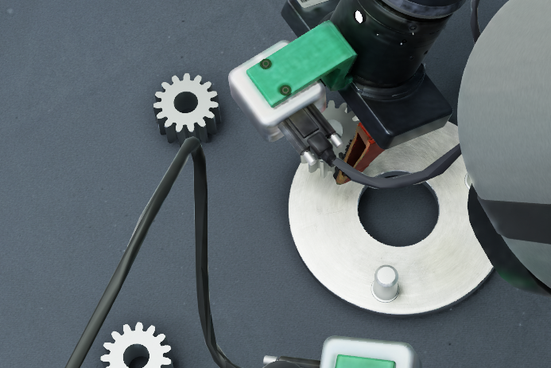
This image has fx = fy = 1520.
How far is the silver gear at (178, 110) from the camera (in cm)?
100.6
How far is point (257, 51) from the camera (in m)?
1.015
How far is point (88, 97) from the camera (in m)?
1.005
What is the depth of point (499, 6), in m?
1.021
